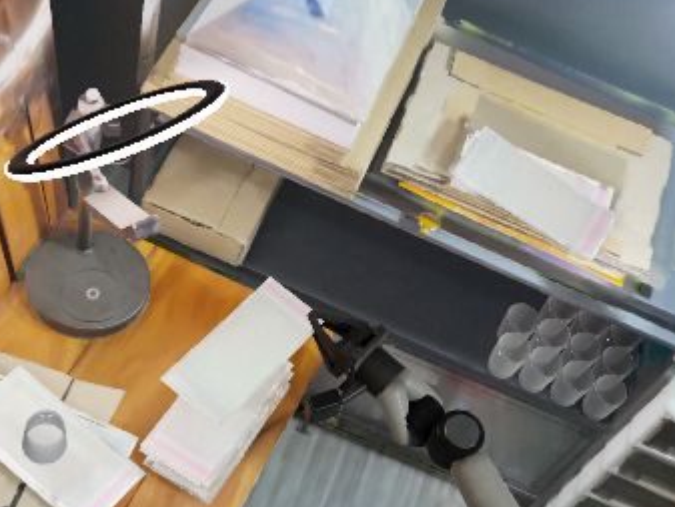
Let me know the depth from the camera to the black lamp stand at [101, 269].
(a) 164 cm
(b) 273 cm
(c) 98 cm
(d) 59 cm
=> a
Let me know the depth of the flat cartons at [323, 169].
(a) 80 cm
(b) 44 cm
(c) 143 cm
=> c
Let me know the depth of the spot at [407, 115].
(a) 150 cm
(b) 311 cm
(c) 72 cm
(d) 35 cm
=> a
